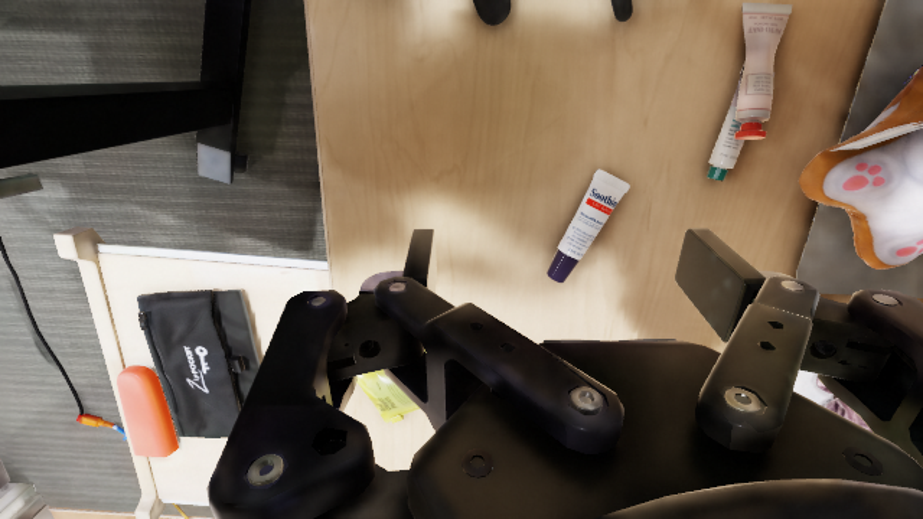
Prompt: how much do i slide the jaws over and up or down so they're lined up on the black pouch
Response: 29.6 centimetres to the left and 24.0 centimetres down

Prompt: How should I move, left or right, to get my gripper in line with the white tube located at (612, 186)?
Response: Right

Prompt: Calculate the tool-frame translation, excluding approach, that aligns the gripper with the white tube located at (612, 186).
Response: 7.0 centimetres to the right and 2.9 centimetres down

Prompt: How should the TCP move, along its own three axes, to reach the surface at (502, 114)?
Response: 0.7 centimetres to the left, 1.7 centimetres up and 16.2 centimetres forward

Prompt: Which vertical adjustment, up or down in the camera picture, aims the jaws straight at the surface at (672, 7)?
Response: Up

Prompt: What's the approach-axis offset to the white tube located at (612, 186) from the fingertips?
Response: Approx. 14.9 centimetres

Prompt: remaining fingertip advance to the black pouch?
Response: Approx. 20.4 centimetres

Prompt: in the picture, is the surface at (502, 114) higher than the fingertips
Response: Yes

